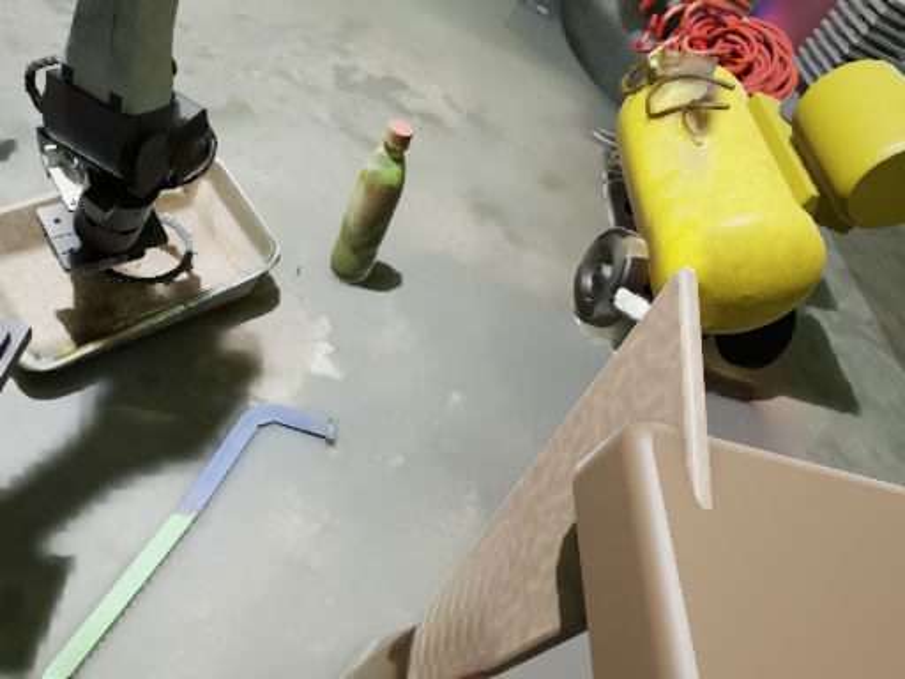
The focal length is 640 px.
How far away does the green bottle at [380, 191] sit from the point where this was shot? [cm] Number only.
76.5

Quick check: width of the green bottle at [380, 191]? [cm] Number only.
5.7

